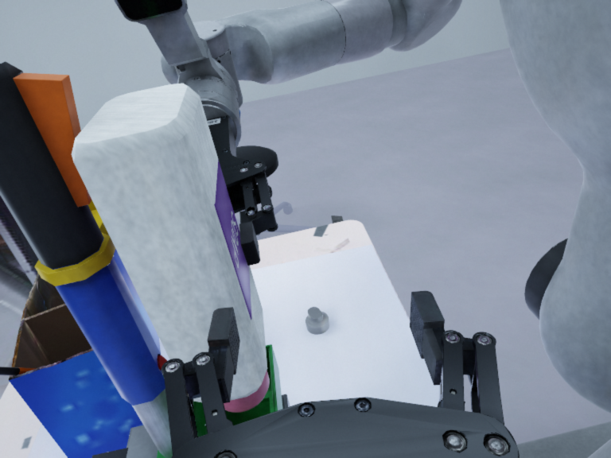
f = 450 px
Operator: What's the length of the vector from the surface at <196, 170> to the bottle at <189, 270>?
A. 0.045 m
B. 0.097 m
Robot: A
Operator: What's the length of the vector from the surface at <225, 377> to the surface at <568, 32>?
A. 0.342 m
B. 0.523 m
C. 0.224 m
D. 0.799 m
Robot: C
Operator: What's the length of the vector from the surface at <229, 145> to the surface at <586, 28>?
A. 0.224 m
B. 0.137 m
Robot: A
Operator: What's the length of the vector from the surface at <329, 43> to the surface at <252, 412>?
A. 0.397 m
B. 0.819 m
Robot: A
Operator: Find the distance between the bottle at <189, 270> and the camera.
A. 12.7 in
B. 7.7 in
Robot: B
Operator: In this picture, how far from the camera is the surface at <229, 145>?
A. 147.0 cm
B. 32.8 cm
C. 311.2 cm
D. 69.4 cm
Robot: B
